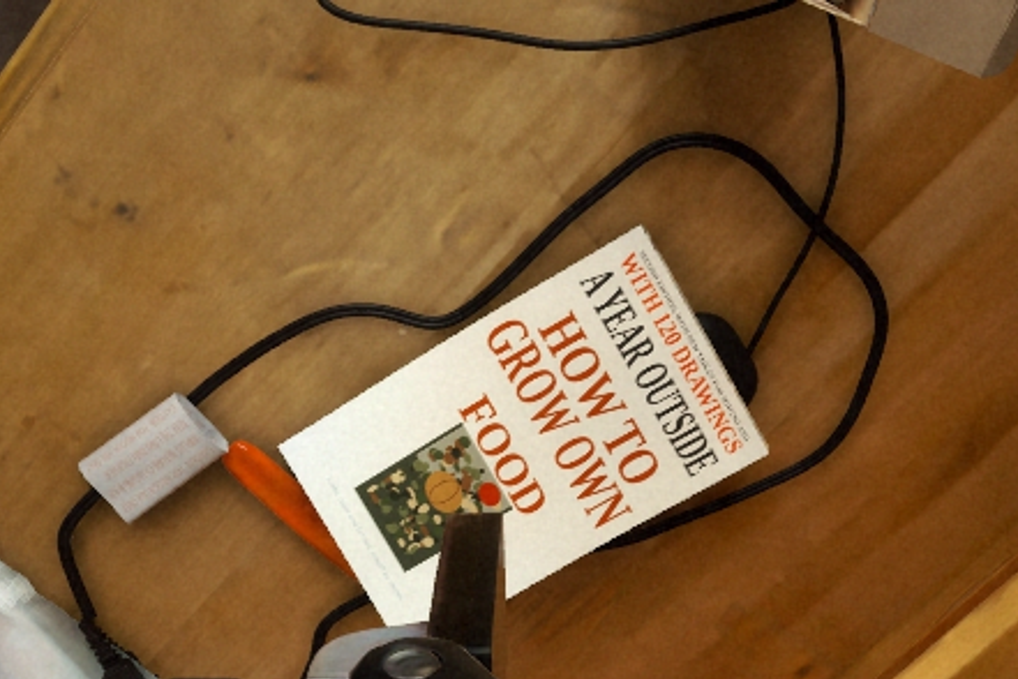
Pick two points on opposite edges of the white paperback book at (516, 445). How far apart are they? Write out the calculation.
Physical size: about 17.8 cm
Edges: (339, 547), (708, 337)
Apparent size = sqrt((708 - 339)^2 + (547 - 337)^2) = 425 px
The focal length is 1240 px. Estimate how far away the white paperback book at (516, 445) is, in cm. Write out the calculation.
Depth = focal length * physical size / apparent size = 1240 * 17.8 / 425 = 51.9 cm
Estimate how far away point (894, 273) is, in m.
0.529
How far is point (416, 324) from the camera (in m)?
0.518
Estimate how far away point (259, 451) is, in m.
0.531
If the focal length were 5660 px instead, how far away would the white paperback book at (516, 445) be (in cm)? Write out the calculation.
Depth = focal length * physical size / apparent size = 5660 * 17.8 / 425 = 237.1 cm
